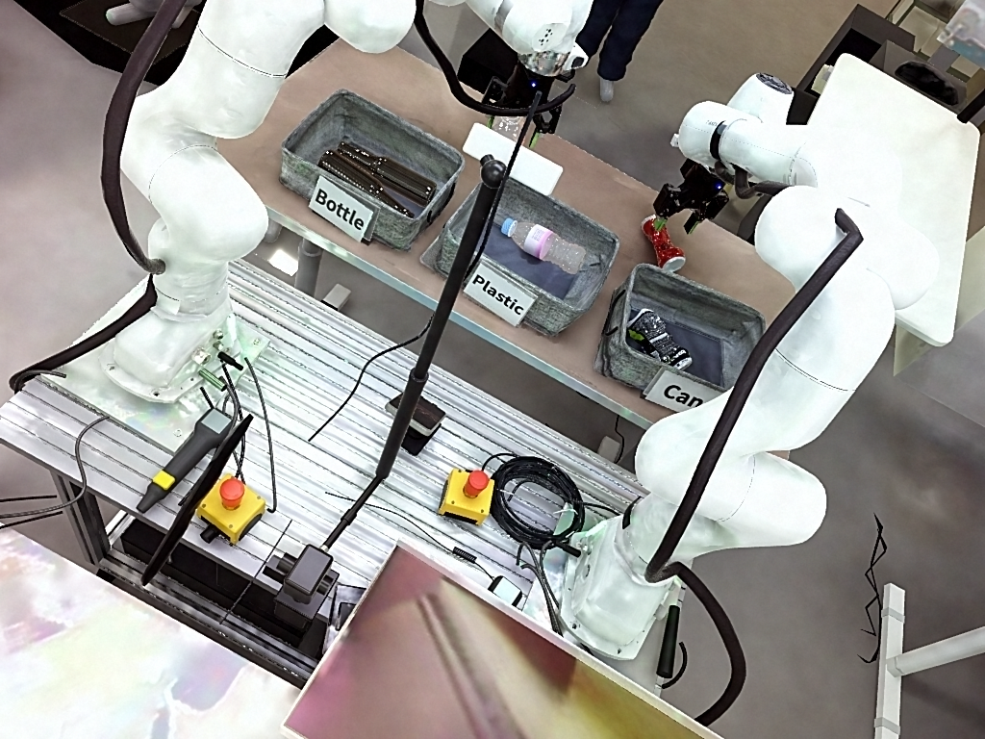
1. How far is the bottle sign at column 353, row 216 from where the picture was taken? Report lengths in feet. Format: JSON
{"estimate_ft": 4.2}
2. Which lies at a shorter distance from the camera: the emergency stop button at column 226, row 496 or the black crushed can at column 641, row 332? Format: JSON
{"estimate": "emergency stop button"}
3. Give me the longest visible dimension of the plastic sign at column 508, row 293. Report lengths in feet. Format: JSON
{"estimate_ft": 0.4}
4. Tell me how far it is between the water bottle at column 543, row 238 and the enabling switch at column 166, row 480. Report lengths in feet. Format: JSON
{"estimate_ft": 2.5}
5. How long is the bottle sign at column 353, row 216 from one end to the other? Report lengths in feet. Format: JSON
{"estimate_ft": 0.4}
6. camera to the plastic sign at column 508, row 293 distance pls
Report lengths in feet. Format: JSON
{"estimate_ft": 4.2}
